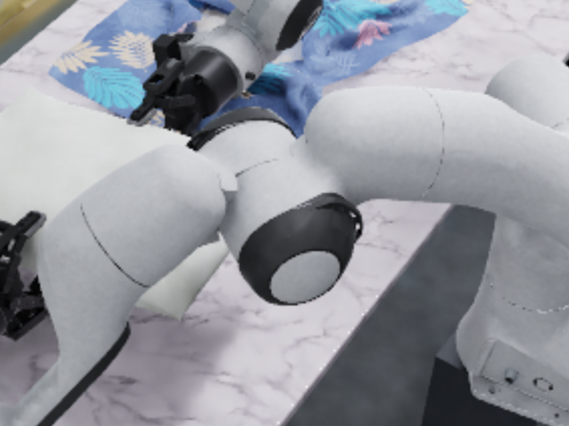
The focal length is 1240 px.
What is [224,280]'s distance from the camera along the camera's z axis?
1.604 metres

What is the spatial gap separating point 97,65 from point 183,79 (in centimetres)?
34.2

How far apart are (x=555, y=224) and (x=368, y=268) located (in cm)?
43.1

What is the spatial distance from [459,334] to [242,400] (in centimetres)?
28.1

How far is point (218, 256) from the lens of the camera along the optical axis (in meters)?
1.349

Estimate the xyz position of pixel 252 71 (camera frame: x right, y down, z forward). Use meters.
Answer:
(-0.042, -0.186, 1.631)

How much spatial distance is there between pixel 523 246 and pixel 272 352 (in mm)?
349

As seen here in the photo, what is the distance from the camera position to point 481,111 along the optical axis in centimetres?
119.4

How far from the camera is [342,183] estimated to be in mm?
1146

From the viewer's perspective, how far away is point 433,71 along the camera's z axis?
6.177ft

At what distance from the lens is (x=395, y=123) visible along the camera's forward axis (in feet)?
3.749

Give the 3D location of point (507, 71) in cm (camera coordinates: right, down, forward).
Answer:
(23.4, -14.9, 132.9)

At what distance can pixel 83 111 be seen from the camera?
1.565 meters

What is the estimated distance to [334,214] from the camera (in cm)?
112.6

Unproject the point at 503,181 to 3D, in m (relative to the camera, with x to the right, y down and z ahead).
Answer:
(0.208, -0.030, 1.203)

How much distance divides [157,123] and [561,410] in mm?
688

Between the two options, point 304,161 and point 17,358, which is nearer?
point 304,161

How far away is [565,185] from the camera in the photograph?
3.962 ft

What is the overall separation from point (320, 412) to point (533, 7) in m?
0.848
